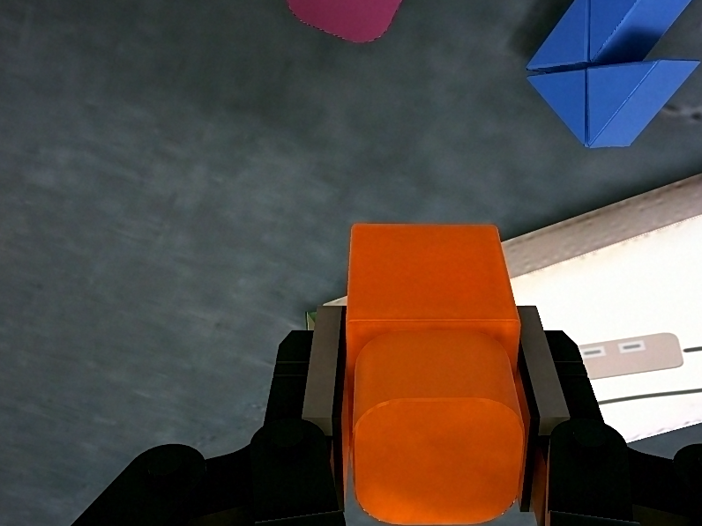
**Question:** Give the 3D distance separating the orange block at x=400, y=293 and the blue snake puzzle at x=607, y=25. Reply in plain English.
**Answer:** Looks like 4.8 in.

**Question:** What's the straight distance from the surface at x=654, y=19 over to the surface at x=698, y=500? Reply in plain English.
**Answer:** roughly 6.2 in

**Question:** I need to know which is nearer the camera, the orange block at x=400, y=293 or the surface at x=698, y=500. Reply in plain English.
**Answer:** Closer: the surface at x=698, y=500

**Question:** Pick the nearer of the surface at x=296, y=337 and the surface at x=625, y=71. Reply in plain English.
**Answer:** Closer: the surface at x=296, y=337

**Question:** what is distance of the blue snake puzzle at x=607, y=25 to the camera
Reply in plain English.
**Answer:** Approximately 9.2 in.

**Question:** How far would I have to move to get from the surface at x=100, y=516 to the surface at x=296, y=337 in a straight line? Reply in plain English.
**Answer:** ~2.2 in

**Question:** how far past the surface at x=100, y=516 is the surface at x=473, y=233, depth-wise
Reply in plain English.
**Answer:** It's 2.1 in farther away.

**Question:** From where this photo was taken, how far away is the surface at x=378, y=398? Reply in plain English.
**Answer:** Somewhere near 5.4 in.

